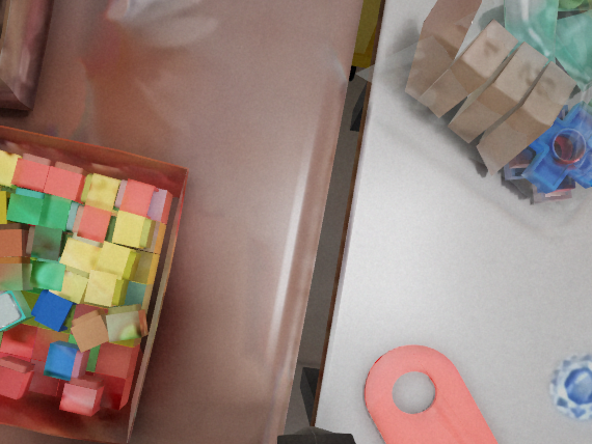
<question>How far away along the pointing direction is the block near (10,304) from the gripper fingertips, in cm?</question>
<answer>3.9 cm forward.</answer>
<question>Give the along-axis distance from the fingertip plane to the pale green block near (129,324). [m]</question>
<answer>0.040 m along the approach axis.</answer>
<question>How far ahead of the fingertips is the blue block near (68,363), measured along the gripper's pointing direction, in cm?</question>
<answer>Still 3.9 cm.</answer>
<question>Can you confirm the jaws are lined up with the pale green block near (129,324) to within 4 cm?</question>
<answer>no</answer>
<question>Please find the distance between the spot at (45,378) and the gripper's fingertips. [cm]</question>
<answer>13.4 cm.</answer>
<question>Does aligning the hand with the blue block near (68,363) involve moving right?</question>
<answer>no</answer>
